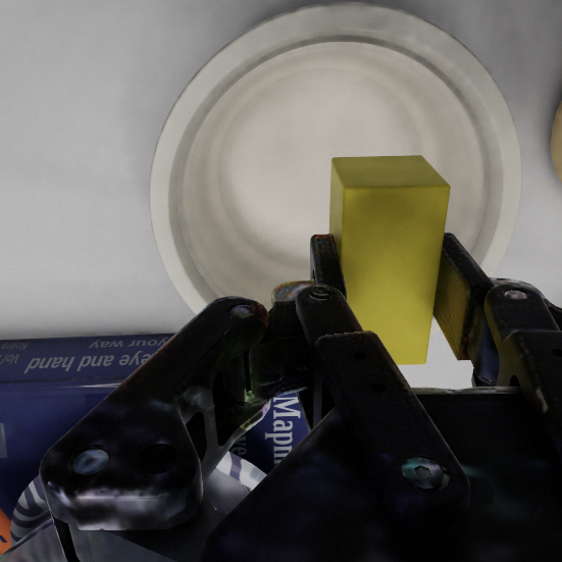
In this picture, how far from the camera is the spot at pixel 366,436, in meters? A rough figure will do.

0.08 meters

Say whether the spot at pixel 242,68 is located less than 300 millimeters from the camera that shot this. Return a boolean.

True

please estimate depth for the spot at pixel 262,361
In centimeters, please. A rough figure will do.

12 centimeters

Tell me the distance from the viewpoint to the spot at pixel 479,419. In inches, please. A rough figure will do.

4 inches

